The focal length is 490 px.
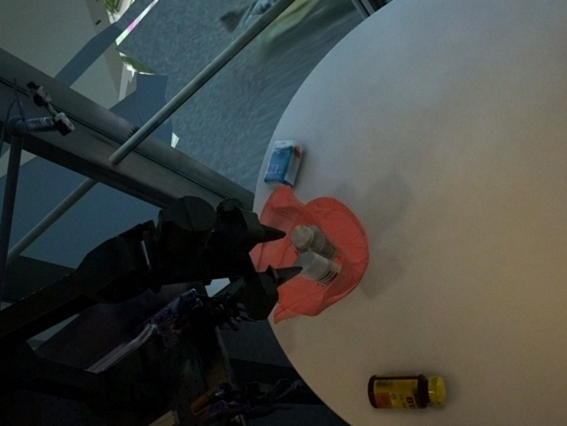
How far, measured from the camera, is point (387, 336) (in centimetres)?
79.7

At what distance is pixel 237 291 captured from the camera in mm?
1062

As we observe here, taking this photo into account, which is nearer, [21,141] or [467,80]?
[467,80]

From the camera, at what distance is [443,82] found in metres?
0.89

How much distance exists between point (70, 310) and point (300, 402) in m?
0.93

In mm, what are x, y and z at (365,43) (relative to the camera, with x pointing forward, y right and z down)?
(1026, 175, -359)

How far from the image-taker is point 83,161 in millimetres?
1521

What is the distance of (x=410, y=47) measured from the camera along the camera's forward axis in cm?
96.0

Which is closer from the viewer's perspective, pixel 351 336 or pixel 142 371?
pixel 351 336

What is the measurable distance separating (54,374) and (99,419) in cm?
34.0

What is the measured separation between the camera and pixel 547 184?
73.5 cm

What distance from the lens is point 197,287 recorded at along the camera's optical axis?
1061mm

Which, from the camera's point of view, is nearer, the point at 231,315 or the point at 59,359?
the point at 231,315

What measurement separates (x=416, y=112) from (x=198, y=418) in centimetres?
71.1

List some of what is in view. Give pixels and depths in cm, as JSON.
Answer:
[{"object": "brown bottle", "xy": [417, 397], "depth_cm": 69.5}]

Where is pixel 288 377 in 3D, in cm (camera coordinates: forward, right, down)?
(131.7, 1.4, 44.5)

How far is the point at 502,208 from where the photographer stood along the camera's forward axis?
2.494ft

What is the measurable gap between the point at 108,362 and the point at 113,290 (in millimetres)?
558
